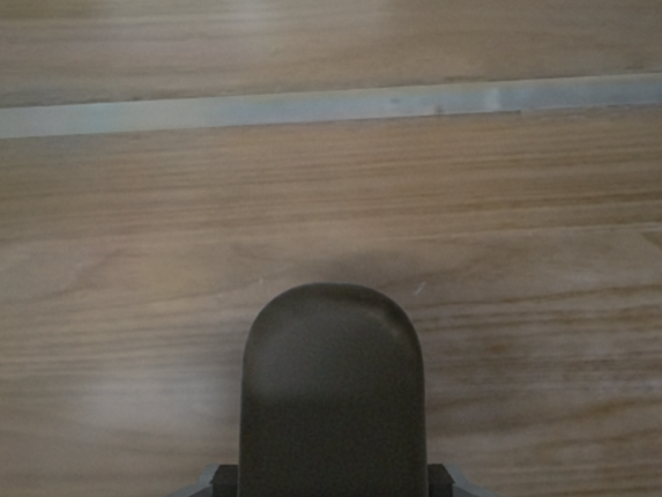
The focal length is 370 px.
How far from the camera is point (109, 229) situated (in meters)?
0.20

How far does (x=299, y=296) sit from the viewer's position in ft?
0.41

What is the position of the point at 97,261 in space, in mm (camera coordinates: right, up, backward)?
(-125, -7, -195)

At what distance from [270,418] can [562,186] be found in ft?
0.62

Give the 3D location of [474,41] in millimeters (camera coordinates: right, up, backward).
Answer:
(83, 120, -214)

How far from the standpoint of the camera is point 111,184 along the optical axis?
200mm

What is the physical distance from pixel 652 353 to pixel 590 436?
53mm

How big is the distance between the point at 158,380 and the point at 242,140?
0.439 ft

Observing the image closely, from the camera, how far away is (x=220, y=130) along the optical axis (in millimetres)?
205

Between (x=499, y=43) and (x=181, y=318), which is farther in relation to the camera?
(x=499, y=43)

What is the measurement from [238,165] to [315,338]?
0.391 feet

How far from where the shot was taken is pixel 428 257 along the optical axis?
199mm

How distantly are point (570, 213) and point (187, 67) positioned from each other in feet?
0.75

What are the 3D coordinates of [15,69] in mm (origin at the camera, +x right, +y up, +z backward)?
(-183, 104, -207)

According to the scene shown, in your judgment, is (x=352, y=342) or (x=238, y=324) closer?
(x=352, y=342)

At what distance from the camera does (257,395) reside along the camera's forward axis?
0.12m

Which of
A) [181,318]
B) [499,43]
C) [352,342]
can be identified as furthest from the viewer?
[499,43]

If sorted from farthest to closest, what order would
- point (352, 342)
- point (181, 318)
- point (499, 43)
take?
point (499, 43)
point (181, 318)
point (352, 342)

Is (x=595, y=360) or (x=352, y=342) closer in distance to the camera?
(x=352, y=342)

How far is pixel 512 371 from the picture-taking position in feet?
0.63

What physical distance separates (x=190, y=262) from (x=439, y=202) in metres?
0.14

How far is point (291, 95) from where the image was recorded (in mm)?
208

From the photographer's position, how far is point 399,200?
202mm
